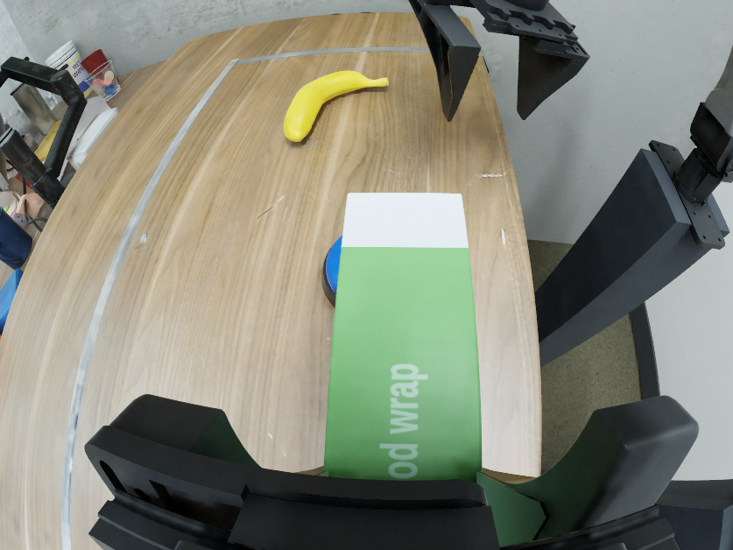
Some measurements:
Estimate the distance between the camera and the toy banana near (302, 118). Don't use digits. three hundred sixty-five millimetres
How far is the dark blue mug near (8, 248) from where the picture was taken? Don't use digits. three hundred seventy-three millimetres
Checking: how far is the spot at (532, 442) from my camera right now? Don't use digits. two hundred seventeen millimetres
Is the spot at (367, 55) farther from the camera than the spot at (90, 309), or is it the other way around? the spot at (367, 55)
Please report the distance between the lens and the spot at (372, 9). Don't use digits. six hundred six millimetres
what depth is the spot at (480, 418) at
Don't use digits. one hundred twelve millimetres
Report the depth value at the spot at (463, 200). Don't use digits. three hundred twenty-eight millimetres
